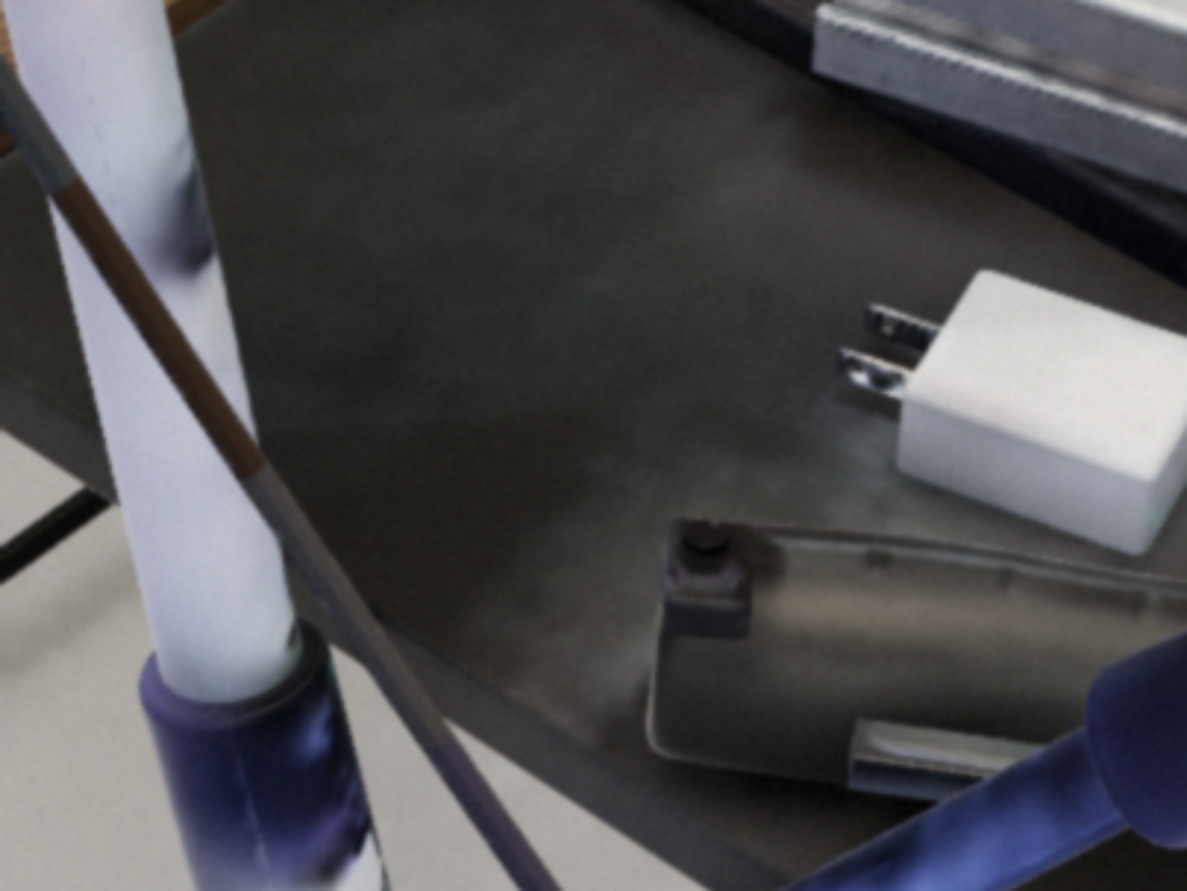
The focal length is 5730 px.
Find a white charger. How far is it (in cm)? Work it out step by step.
Pixel: (1032, 392)
Endpoints: (987, 505), (1059, 294)
Size in the image = sqrt((1059 - 987)^2 + (505 - 294)^2) = 223 px
True size: about 4.0 cm
Distance from the camera = focal length * true size / size in the image = 5730 * 4.0 / 223 = 102.8 cm
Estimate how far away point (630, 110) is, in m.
1.058
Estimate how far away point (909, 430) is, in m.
0.987
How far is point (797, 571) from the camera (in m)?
0.920
